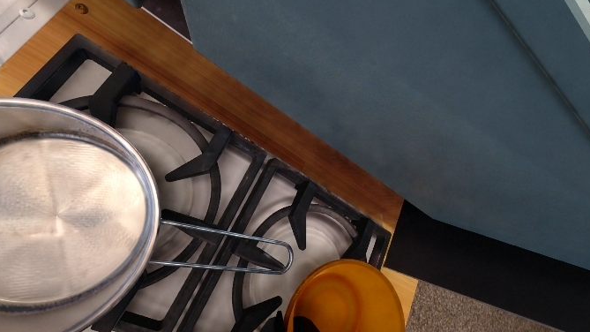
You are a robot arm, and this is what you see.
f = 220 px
the depth at the silver metal pan at x=91, y=207? Reply in plain English.
=> The silver metal pan at x=91, y=207 lies at roughly 0.104 m from the camera.
the depth at the surface at x=354, y=328? Reply in plain English.
=> The surface at x=354, y=328 lies at roughly 0.152 m from the camera.
the depth at the surface at x=256, y=258? Reply in plain English.
=> The surface at x=256, y=258 lies at roughly 0.142 m from the camera.
the depth at the surface at x=294, y=298? Reply in plain English.
=> The surface at x=294, y=298 lies at roughly 0.117 m from the camera.
the depth at the surface at x=490, y=308? Reply in plain English.
=> The surface at x=490, y=308 lies at roughly 1.227 m from the camera.
the depth at the surface at x=120, y=154? Reply in plain English.
=> The surface at x=120, y=154 lies at roughly 0.111 m from the camera.
Need depth of the surface at x=130, y=97 from the camera. Reply in plain English.
=> In camera coordinates, the surface at x=130, y=97 has a depth of 0.123 m.
Measure the surface at x=265, y=95 to the silver metal pan at x=91, y=207, straight line. Reply in plain English.
=> The distance from the surface at x=265, y=95 to the silver metal pan at x=91, y=207 is 0.112 m.
